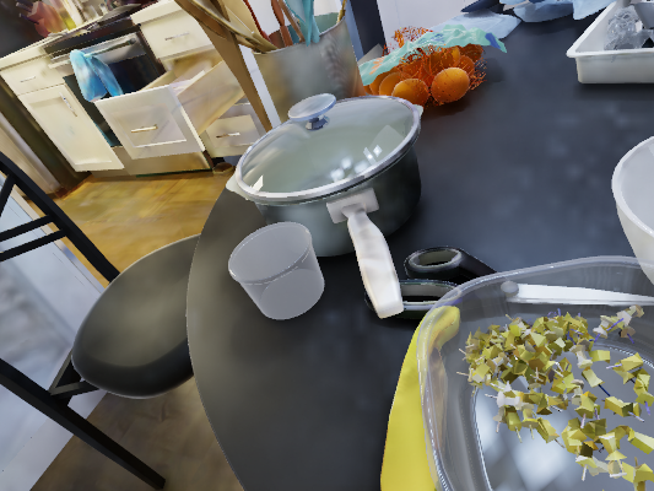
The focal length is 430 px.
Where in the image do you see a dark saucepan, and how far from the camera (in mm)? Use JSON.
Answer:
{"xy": [356, 216], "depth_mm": 360}

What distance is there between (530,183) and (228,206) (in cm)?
38.5

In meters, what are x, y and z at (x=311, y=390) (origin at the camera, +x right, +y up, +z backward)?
(-0.012, -0.112, -0.332)

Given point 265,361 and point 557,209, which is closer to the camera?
point 265,361

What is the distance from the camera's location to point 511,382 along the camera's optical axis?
28.0 centimetres

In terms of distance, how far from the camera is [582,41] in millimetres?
544

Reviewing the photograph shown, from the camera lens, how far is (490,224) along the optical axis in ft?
1.343

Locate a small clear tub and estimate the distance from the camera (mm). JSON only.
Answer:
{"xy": [286, 259], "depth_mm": 369}

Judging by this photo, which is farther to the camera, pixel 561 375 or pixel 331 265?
pixel 331 265

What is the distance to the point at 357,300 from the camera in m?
0.390

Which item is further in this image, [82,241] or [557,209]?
[82,241]

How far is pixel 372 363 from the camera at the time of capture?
13.10 inches

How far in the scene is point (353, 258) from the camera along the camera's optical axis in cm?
43.5

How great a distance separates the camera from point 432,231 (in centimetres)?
42.8

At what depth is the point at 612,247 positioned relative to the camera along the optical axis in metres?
0.343

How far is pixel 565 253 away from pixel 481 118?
10.95 inches

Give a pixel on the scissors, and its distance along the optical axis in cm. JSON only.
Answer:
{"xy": [427, 279], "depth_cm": 37.3}

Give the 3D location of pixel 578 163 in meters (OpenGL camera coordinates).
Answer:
(0.257, 0.083, -0.435)

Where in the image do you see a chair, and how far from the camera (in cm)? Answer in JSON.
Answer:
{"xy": [106, 351], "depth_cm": 88.3}

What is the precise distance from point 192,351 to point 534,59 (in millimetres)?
639

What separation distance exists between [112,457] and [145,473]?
108 millimetres

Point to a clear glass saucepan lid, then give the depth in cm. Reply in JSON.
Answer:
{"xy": [371, 136], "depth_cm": 40.5}

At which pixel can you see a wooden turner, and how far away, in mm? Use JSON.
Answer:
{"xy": [258, 41], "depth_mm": 533}
